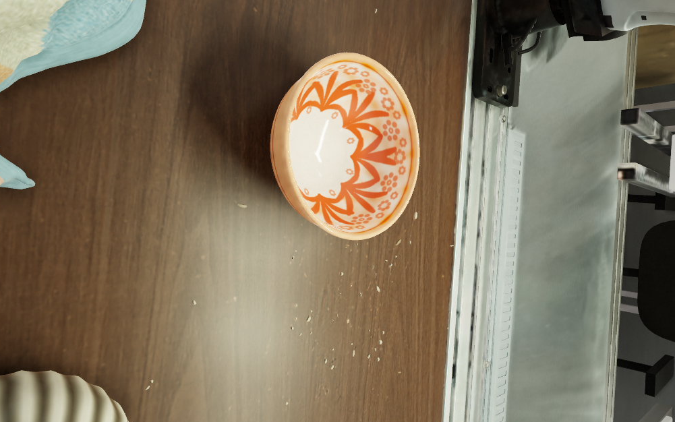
The surface at (450,20) is how far from the surface at (615,69)?
51.3 centimetres

Work out how far the surface at (181,367) is from the camera's viewpoint.
24.7 centimetres

From this vantage point, how far off is the surface at (642,260)?
157.1 centimetres

Measure how far the surface at (642,260) and the surface at (218,411) are from each other.
180.5 centimetres

Need the farther of the surface at (218,411) and the surface at (450,20) from the camera.
the surface at (450,20)

